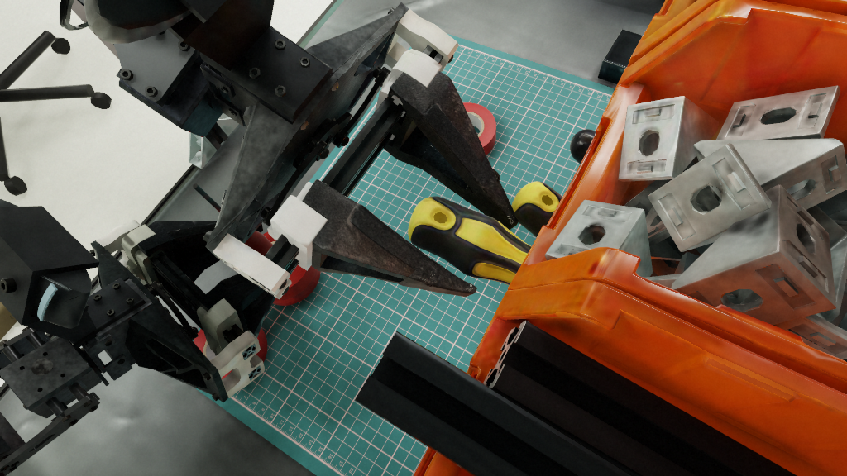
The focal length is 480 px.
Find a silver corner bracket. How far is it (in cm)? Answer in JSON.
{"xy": [682, 203], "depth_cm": 13.9}
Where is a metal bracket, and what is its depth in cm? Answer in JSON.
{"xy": [790, 281], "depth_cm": 11.0}
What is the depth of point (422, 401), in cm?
12.5
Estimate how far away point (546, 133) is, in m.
0.480
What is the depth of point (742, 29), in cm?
14.8
